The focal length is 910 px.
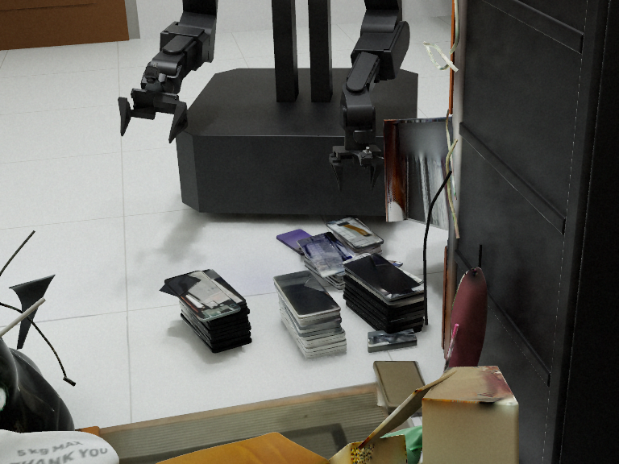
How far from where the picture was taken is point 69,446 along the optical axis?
1.132 metres

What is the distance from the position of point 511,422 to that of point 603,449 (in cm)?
33.3

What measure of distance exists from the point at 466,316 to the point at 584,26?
51.0 cm

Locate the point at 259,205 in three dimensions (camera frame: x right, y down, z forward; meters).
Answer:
(-0.125, -0.068, 2.294)

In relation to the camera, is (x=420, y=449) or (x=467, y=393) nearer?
(x=467, y=393)

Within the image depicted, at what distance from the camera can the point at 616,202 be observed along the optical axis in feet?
3.593

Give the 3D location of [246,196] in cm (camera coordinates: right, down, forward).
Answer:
(-15.9, -9.0, 228.8)

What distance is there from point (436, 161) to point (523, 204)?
47.3 centimetres

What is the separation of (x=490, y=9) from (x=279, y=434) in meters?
0.683

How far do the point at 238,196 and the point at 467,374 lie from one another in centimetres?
119.2

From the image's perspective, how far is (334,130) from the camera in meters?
2.226

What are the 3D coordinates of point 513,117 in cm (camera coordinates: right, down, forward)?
(29.1, -16.3, 129.6)

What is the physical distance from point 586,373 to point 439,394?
0.746 ft

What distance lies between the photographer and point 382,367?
168.4 cm

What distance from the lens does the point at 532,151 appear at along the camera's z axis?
1.245 metres

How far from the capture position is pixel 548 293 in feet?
4.084

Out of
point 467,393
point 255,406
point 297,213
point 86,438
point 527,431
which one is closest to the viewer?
point 467,393

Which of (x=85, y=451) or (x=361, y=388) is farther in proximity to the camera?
(x=361, y=388)

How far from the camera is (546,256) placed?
1236 mm

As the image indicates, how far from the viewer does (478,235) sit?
1499 millimetres

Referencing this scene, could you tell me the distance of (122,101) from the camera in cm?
192.3

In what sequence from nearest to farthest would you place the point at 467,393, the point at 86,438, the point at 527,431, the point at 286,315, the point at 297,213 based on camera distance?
the point at 467,393 → the point at 86,438 → the point at 527,431 → the point at 286,315 → the point at 297,213

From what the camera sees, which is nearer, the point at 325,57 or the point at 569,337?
the point at 569,337
